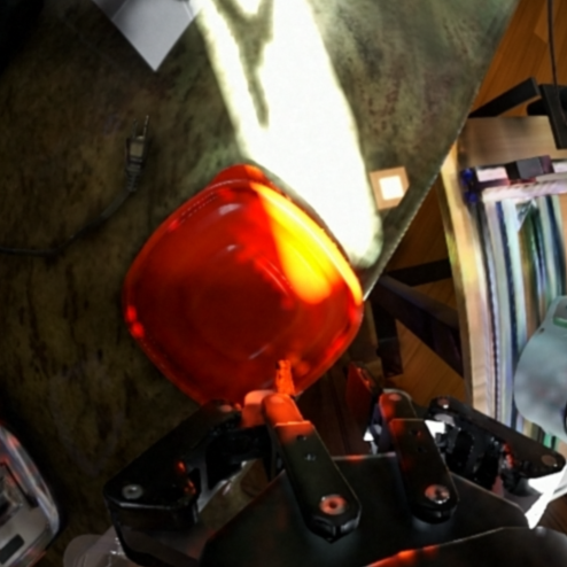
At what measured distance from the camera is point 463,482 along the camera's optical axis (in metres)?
0.076

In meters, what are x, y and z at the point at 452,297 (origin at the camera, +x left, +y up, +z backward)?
(-0.614, -0.043, -1.170)

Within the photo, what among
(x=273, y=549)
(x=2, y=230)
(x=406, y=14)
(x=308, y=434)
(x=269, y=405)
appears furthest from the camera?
(x=2, y=230)

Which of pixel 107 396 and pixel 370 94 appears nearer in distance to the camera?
pixel 370 94

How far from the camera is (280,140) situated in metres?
0.235

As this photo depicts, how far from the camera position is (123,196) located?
232mm

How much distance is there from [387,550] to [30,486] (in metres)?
0.343

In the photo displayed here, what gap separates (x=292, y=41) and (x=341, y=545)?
0.956 feet

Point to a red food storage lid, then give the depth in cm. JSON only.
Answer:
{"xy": [187, 282], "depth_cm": 24.3}

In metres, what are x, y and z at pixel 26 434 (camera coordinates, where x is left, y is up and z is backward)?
(0.255, -0.143, -0.257)

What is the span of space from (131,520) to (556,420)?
1.259 ft

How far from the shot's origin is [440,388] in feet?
3.993

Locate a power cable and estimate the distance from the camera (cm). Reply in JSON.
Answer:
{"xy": [136, 150], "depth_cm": 21.9}

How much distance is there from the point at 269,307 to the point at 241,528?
18.4 centimetres

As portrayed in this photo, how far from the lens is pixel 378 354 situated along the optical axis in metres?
1.154

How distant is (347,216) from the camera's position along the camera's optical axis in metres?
0.242

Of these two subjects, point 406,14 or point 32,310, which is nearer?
point 406,14

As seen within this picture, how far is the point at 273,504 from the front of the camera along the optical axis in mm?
71

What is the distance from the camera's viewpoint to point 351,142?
23.5 centimetres
